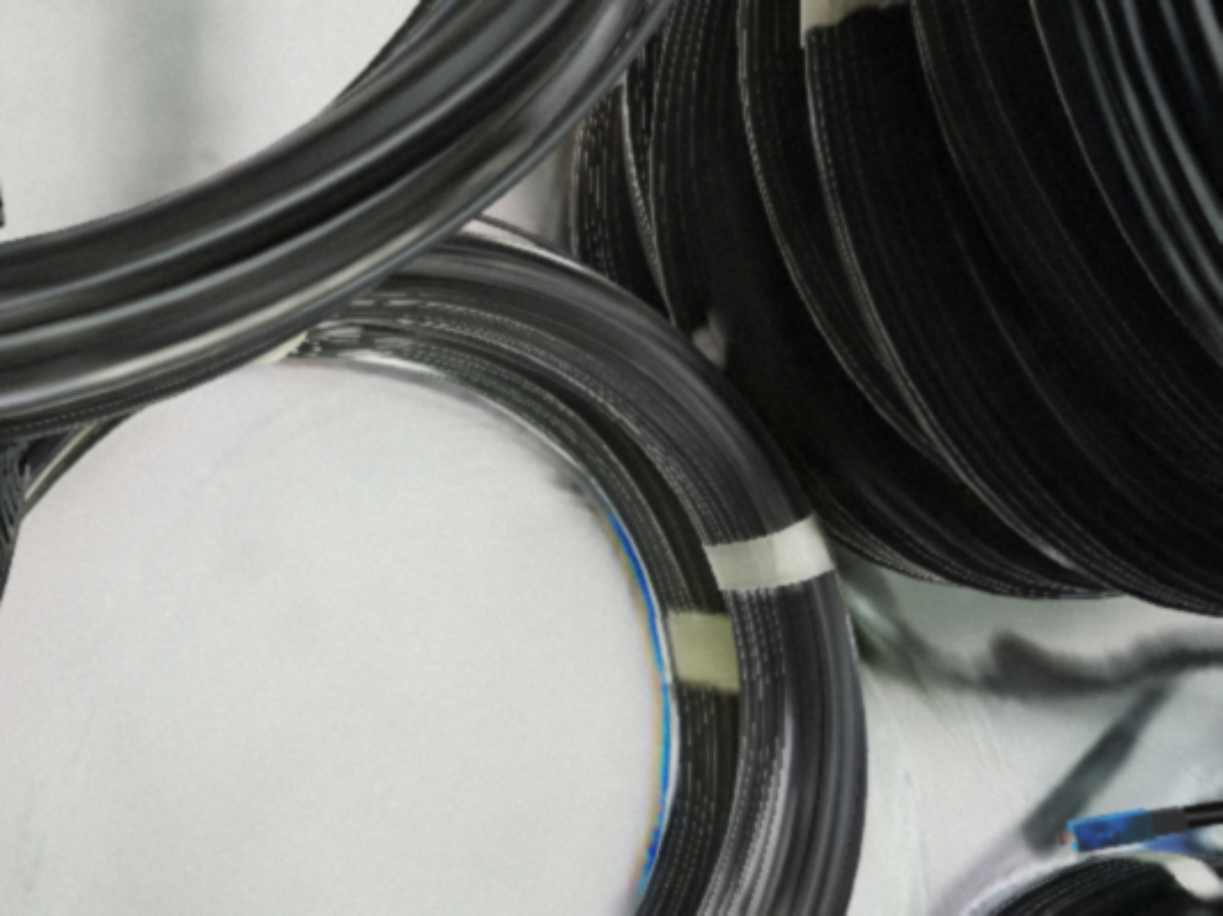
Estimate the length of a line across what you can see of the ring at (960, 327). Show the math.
True size ≈ 15.3 cm
Edge pixels: (800, 32), (1168, 608)
Size in the image = √((1168 - 800)² + (608 - 32)²) = 684 px
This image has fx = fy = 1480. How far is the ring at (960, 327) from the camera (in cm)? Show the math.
Depth = focal length × true size / size in the image = 1480 × 15.3 / 684 = 33.1 cm
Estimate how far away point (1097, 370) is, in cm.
30.5
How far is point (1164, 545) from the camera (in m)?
0.315
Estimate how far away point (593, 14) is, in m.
0.194
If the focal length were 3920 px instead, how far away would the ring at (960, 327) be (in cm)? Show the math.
Depth = focal length × true size / size in the image = 3920 × 15.3 / 684 = 87.7 cm
